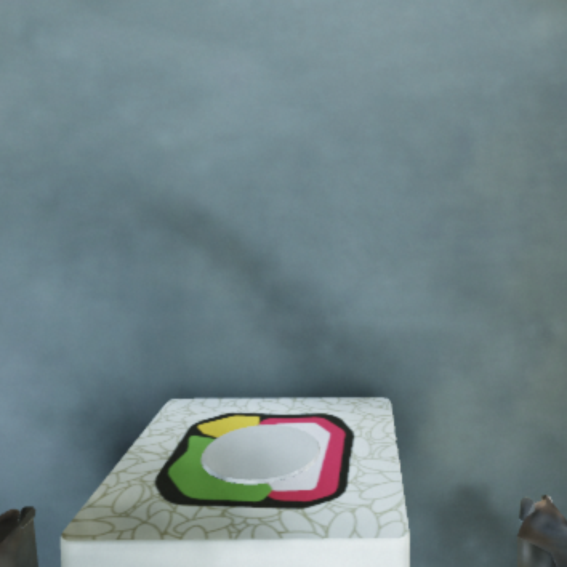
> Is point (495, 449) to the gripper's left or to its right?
Right, that's it.
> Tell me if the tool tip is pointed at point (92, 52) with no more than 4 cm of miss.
No
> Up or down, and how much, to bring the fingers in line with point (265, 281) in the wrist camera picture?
About 2.2 cm up.
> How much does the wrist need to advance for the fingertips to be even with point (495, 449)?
Around 2.0 cm to go.
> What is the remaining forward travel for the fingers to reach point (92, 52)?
Point (92, 52) is 3.7 cm ahead.
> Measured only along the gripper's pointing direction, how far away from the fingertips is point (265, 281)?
Approx. 2.7 cm.
